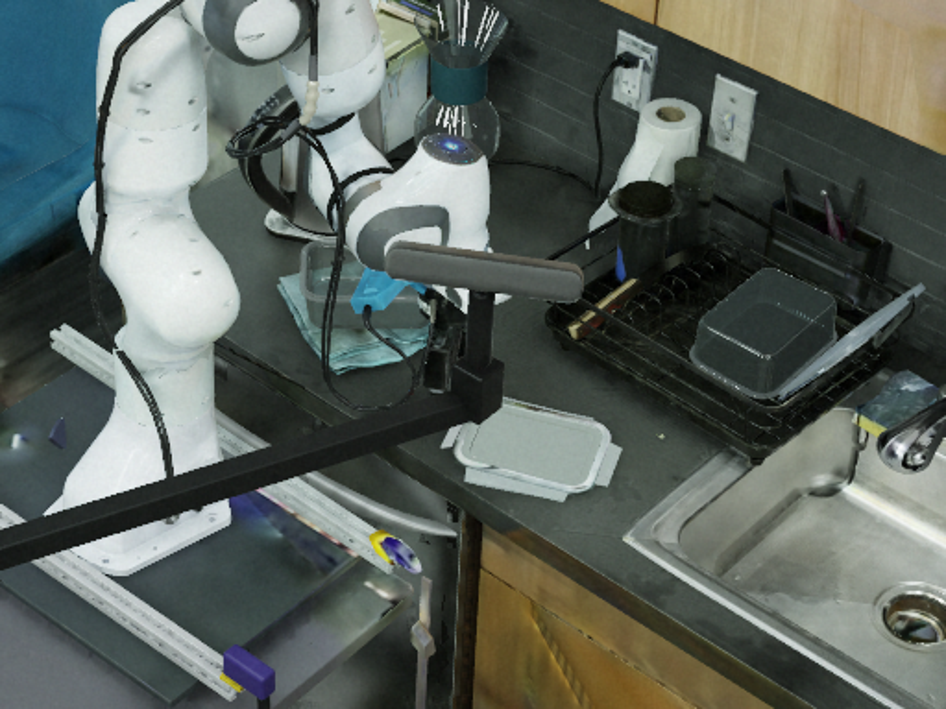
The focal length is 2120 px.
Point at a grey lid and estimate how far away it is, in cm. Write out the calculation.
Pixel: (904, 303)
Edge pixels: (782, 400), (912, 303)
Span in pixels = √((912 - 782)² + (400 - 303)²) = 162 px
Physical span ≈ 19.6 cm
Distance = focal length · physical span / span in pixels = 2120 · 19.6 / 162 = 256.5 cm
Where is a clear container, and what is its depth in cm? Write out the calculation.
Pixel: (778, 349)
Edge pixels: (730, 293), (800, 372)
Span in pixels = √((800 - 730)² + (372 - 293)²) = 106 px
Physical span ≈ 13.3 cm
Distance = focal length · physical span / span in pixels = 2120 · 13.3 / 106 = 266.0 cm
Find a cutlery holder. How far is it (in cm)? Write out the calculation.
Pixel: (795, 235)
Edge pixels: (806, 278), (838, 214)
Span in pixels = √((838 - 806)² + (278 - 214)²) = 72 px
Physical span ≈ 9.4 cm
Distance = focal length · physical span / span in pixels = 2120 · 9.4 / 72 = 276.8 cm
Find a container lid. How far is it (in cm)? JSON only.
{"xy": [545, 453], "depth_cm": 259.9}
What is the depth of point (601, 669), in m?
2.588
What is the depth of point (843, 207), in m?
2.768
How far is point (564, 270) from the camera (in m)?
1.837
